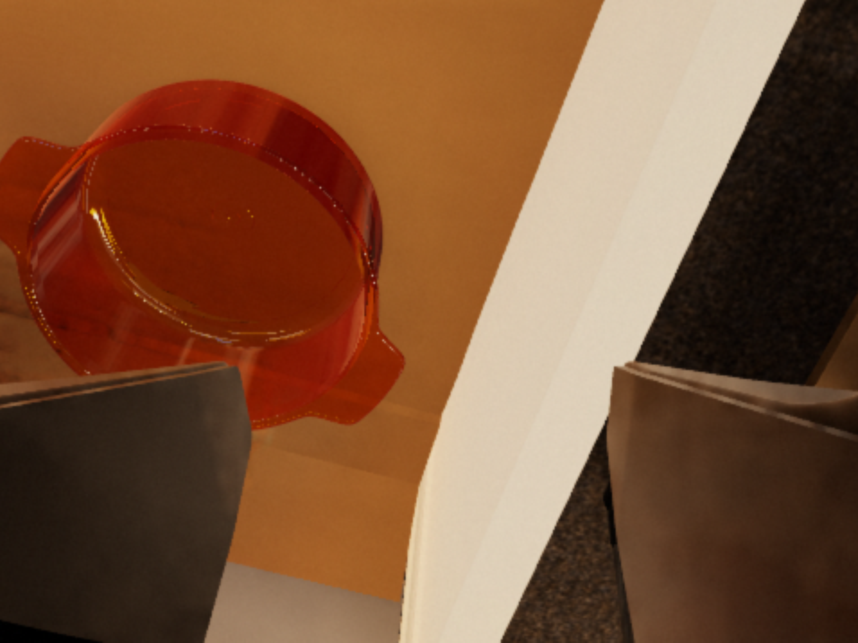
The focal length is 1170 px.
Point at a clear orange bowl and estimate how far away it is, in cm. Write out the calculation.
Location: (153, 196)
Edge pixels: (23, 292), (382, 234)
Apparent size = sqrt((382 - 23)^2 + (292 - 234)^2) = 364 px
Physical size: about 8.7 cm
Depth = focal length * physical size / apparent size = 1170 * 8.7 / 364 = 28.0 cm
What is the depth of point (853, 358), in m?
0.637
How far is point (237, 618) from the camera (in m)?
0.305
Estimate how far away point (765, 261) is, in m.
0.802
